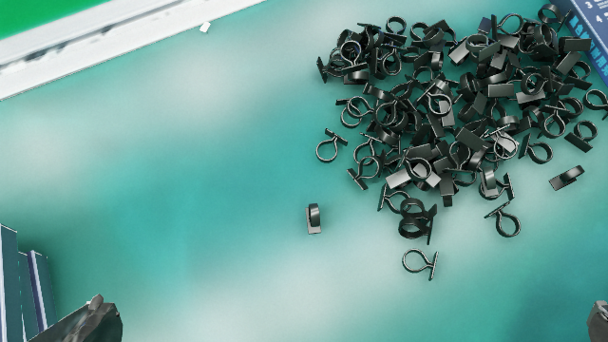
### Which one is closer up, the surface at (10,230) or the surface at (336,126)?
The surface at (10,230).

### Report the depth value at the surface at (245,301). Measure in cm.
26.9 centimeters.

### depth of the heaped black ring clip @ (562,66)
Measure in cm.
30.9 centimeters.

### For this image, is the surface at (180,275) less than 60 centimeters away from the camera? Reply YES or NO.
YES.

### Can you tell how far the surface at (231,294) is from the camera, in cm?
27.0 centimeters.

